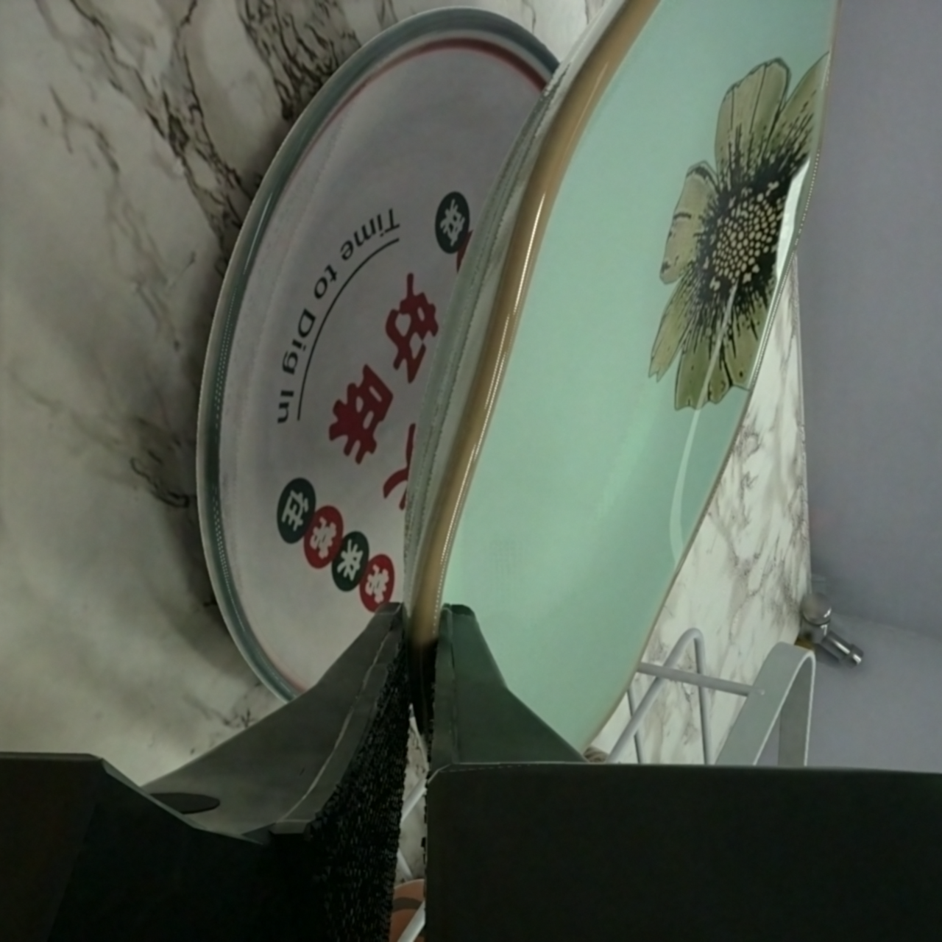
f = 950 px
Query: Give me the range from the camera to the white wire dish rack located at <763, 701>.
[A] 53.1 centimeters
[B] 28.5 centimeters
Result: B
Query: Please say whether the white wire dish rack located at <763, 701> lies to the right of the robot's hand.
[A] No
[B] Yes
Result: B
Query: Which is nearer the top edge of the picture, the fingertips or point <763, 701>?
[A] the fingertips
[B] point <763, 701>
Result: A
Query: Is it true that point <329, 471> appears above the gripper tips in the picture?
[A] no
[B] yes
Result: B
